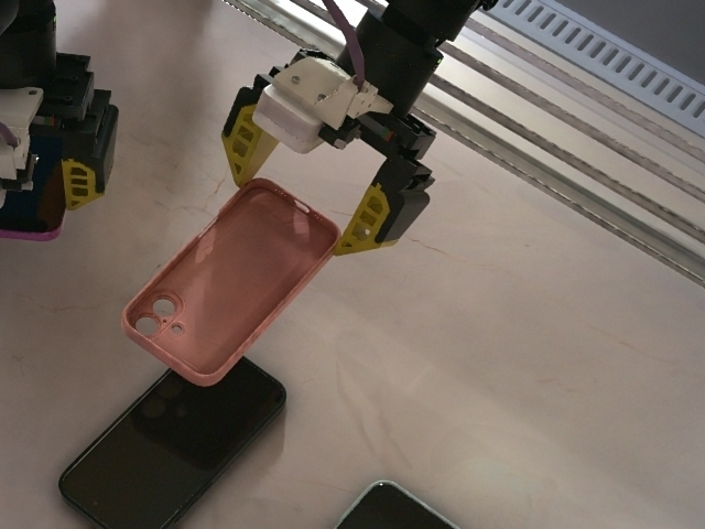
Input: Find the depth of the black phone case near <192, 500>. In feet, please.
Output: 4.2
Input: Out of pixel <585, 148> and pixel <358, 81>, which is closer in?
Output: pixel <358, 81>
Input: How far back from the lens is the pink phone case near <227, 288>, in feet?
Output: 4.3
Input: I want to know how far pixel <550, 274> is from the camera. In feet, please.
Output: 4.6
Input: What depth would a depth sensor at the camera report for pixel <598, 306>, in feet?
Output: 4.6
